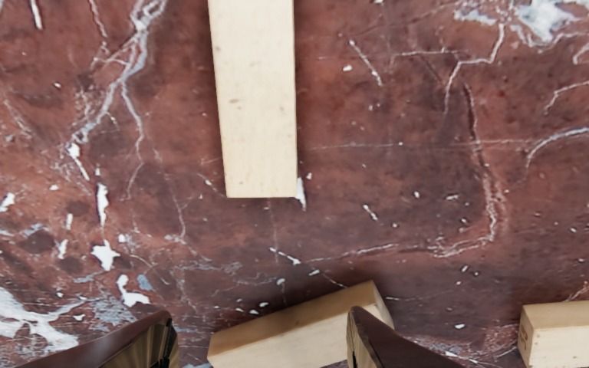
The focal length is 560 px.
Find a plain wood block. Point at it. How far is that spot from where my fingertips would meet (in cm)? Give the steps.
Where the fingertips would meet: pixel (259, 331), depth ≈ 15.9 cm
Plain wood block: pixel (251, 69), depth ≈ 16.7 cm
Ahead = object depth − fingertip depth = 16.7 − 15.9 = 0.8 cm
Right of the fingertips ≈ -0.3 cm
Down from the fingertips ≈ -7.6 cm
Distance = √(ahead² + right² + down²) = √(0.8² + (-0.3)² + (-7.6)²) = 7.6 cm
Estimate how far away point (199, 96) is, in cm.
18.8
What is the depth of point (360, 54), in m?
0.18
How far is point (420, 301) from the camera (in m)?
0.23
